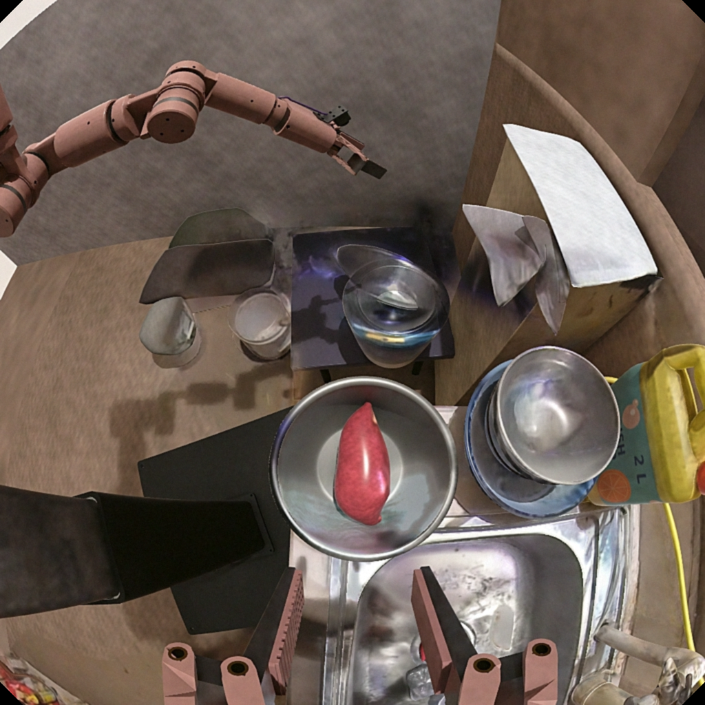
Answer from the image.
**Not the length, the width: how wide is the red sweet potato at pixel (x=352, y=487)?
A) 0.023 m B) 0.041 m C) 0.013 m**
B)

**What's the camera depth reading for the whitish round container at pixel (x=266, y=338)?
A) 2.003 m B) 5.591 m C) 3.347 m D) 1.199 m**
D)

**Which of the red sweet potato at pixel (x=352, y=487) or the white sheet at pixel (x=605, y=219) is the shorter distance from the camera?
A) the red sweet potato B) the white sheet**
A)

**Measure how far the transparent round bowl at pixel (x=395, y=328) and the white sheet at pixel (x=605, y=219) are from each other.
A) 0.283 m B) 0.603 m**
B)

**check: width of the transparent round bowl at pixel (x=395, y=328) < 0.1 m?
A) No B) Yes**
A)

**Which one is closer to the lens, the transparent round bowl at pixel (x=395, y=328) or the beige-grey pipe at pixel (x=600, y=635), in this image?
A) the transparent round bowl B) the beige-grey pipe**
B)

